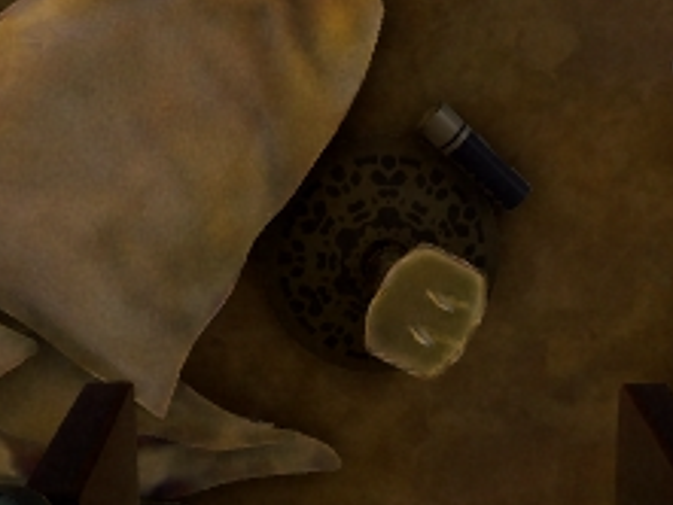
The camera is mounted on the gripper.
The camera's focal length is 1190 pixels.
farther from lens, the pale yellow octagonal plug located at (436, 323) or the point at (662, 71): The point at (662, 71).
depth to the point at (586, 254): 48.1 cm.
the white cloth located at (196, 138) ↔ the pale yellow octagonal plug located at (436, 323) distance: 10.7 cm.
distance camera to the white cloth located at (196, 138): 41.3 cm.
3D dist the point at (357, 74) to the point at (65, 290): 13.6 cm.
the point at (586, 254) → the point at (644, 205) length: 3.1 cm.
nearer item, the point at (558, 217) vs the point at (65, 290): The point at (65, 290).
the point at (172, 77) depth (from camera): 40.7 cm.
